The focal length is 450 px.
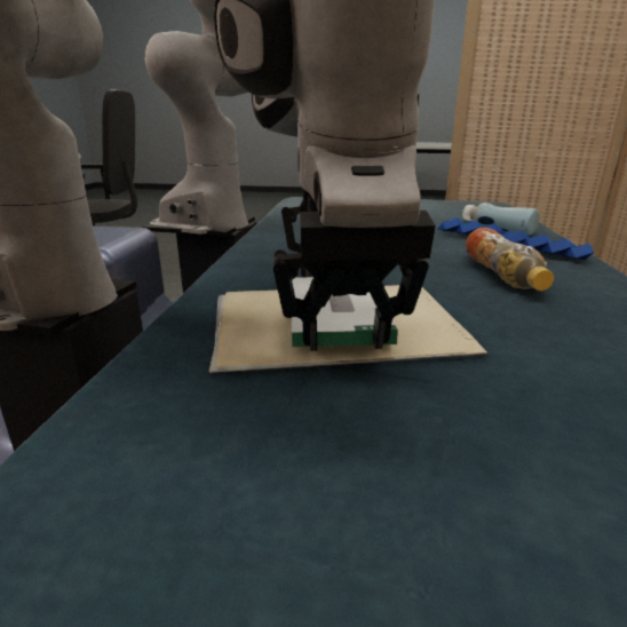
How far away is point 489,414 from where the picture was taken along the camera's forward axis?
394mm

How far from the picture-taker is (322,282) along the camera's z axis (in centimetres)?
40.4

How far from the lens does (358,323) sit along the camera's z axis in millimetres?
488

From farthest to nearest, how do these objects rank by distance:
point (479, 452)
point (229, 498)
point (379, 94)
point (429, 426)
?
point (429, 426) > point (479, 452) > point (229, 498) > point (379, 94)

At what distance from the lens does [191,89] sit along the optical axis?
0.887 m

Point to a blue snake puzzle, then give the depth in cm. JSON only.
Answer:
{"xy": [582, 252], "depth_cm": 79.8}

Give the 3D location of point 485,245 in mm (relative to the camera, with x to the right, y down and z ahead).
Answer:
(286, -113, 745)

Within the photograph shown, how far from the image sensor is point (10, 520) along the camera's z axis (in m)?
0.296

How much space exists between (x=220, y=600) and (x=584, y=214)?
157.6 centimetres

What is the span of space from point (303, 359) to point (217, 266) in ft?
1.231

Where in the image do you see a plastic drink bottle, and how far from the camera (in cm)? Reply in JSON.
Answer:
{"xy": [509, 260], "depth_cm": 66.4}

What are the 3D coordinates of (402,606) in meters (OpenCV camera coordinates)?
(0.047, 0.154, 0.241)

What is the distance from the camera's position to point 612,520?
0.953 ft

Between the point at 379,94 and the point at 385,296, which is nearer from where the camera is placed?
the point at 379,94

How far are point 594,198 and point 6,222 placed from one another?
1.546 m

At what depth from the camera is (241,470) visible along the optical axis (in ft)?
1.096

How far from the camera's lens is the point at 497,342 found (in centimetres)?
51.9

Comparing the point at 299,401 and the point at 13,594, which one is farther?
the point at 299,401

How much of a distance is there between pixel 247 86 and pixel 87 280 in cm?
36.4
